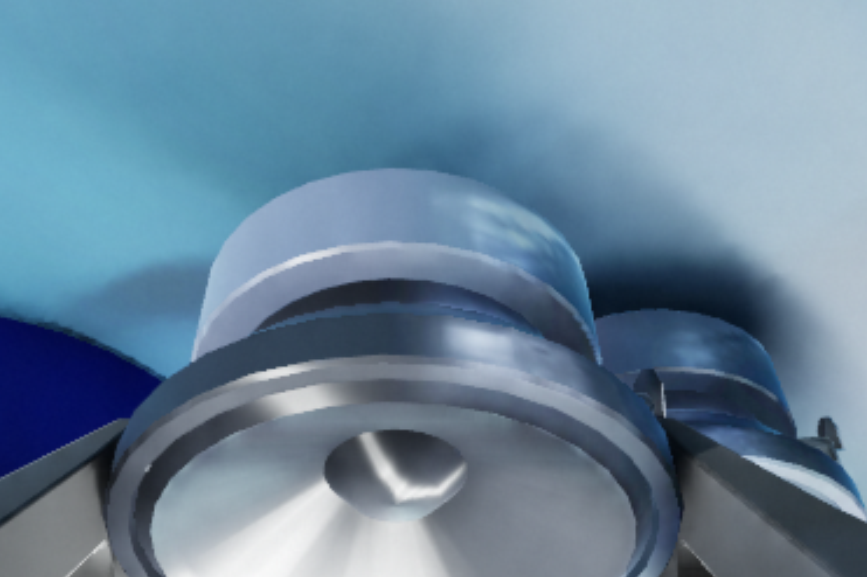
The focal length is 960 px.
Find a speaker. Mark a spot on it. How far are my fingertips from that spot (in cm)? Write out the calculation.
Where the fingertips would meet: pixel (397, 466), depth ≈ 11.4 cm
Speaker: pixel (447, 344), depth ≈ 8.3 cm
Forward = object depth − fingertip depth = 8.3 − 11.4 = -3.1 cm
Right of the fingertips ≈ 0.5 cm
Down from the fingertips ≈ -2.0 cm
Distance = √(forward² + right² + down²) = √((-3.1)² + 0.5² + (-2.0)²) = 3.7 cm
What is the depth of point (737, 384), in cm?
15.4
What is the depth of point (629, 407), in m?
0.09
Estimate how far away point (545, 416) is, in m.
0.09
